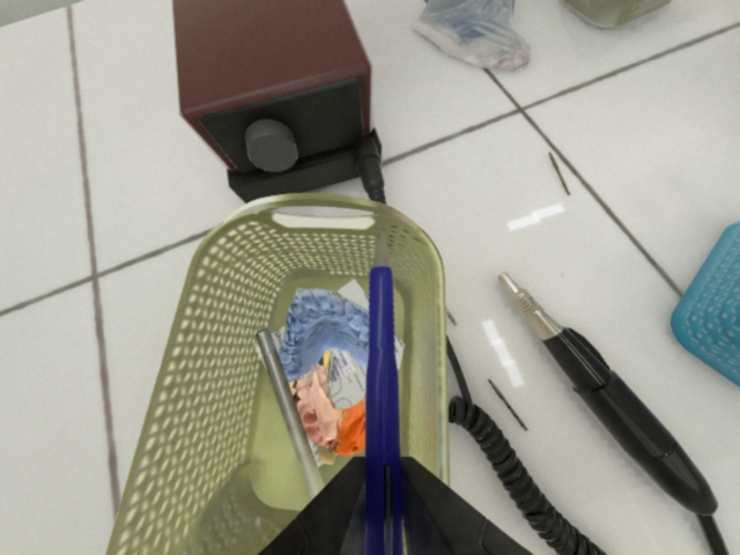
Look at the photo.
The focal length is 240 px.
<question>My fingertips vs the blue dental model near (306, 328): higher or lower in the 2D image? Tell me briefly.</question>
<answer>The fingertips are lower in the 2D image.</answer>
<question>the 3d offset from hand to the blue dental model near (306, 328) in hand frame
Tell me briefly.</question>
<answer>I'd say 4.5 cm left, 4.1 cm up and 8.0 cm forward.</answer>
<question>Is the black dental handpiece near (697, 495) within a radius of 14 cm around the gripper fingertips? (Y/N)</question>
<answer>N</answer>
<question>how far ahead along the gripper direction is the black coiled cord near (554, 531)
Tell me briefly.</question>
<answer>Looks like 7.5 cm.</answer>
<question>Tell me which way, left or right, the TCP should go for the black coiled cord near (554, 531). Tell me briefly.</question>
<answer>The black coiled cord near (554, 531)? right.</answer>
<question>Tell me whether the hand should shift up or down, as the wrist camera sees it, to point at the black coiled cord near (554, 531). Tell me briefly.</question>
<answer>Move down in the image.</answer>
